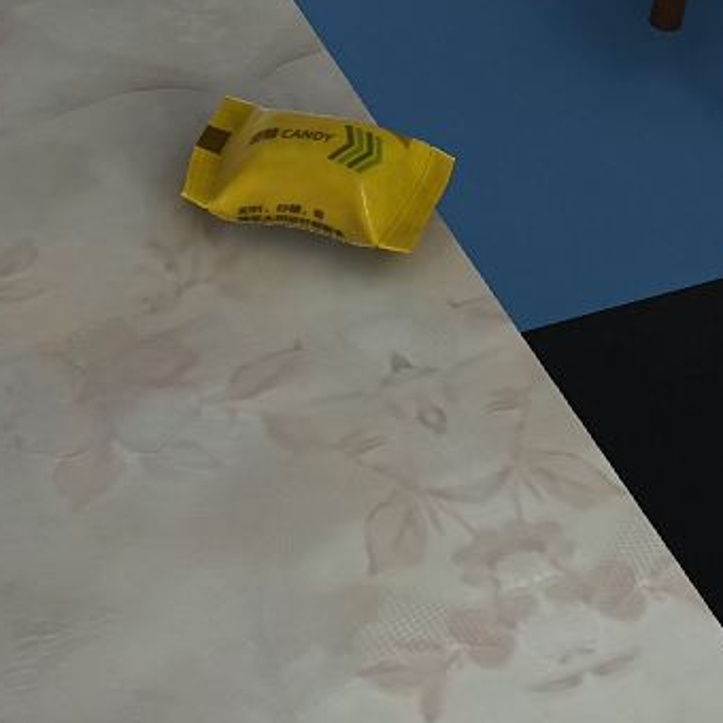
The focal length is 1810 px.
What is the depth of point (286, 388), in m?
0.307
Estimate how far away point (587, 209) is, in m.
1.308
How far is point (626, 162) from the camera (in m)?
1.354
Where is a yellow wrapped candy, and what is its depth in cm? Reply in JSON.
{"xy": [237, 181], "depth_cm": 33.1}
